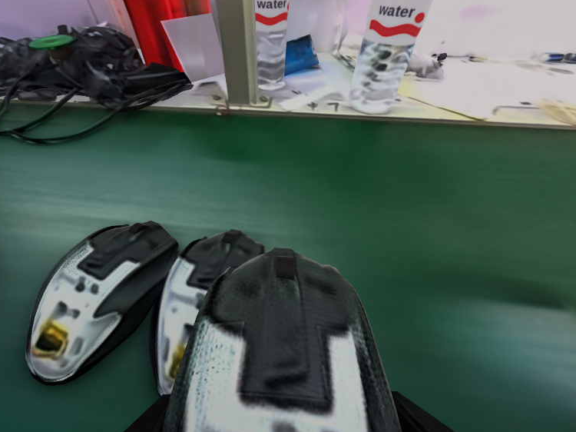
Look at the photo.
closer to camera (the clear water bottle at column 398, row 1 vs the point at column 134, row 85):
clear water bottle at column 398, row 1
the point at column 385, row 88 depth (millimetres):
341
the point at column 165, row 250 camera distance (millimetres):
182
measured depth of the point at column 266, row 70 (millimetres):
394
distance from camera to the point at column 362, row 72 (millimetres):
338
